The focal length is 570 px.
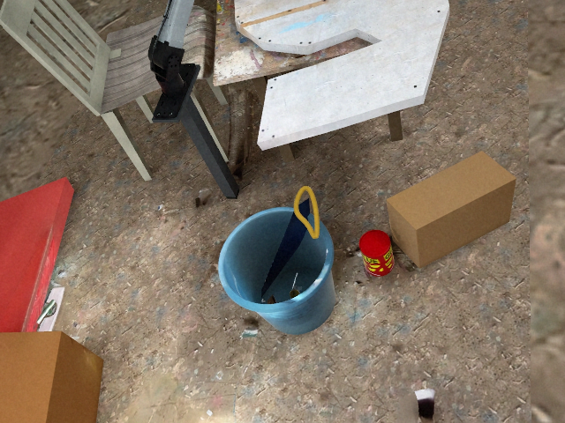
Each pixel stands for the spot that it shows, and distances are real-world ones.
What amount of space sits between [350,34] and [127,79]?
825mm

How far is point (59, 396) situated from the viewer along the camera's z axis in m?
1.519

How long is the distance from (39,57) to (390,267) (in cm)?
119.9

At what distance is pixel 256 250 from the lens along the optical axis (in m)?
1.668

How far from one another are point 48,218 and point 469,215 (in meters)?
1.449

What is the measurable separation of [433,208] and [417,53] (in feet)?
1.315

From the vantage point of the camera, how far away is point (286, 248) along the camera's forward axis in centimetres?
156.8

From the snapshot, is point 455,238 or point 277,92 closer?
point 277,92

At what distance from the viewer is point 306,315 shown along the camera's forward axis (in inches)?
60.76

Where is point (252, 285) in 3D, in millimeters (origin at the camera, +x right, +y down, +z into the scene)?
(-89, 216, 1682)

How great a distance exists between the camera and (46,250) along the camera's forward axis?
2.001 metres

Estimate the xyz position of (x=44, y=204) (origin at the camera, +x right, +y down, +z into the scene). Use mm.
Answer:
(-877, -28, 2116)

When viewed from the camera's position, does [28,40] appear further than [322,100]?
Yes

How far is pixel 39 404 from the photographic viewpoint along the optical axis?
1475 mm

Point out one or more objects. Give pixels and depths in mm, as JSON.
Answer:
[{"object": "carton", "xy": [423, 224], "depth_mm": 1492}, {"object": "chair", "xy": [112, 88], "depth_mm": 1967}, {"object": "white panel", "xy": [391, 65], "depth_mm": 1444}]

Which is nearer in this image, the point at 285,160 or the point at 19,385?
the point at 19,385

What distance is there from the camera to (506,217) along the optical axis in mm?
1647

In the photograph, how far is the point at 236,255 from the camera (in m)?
1.604
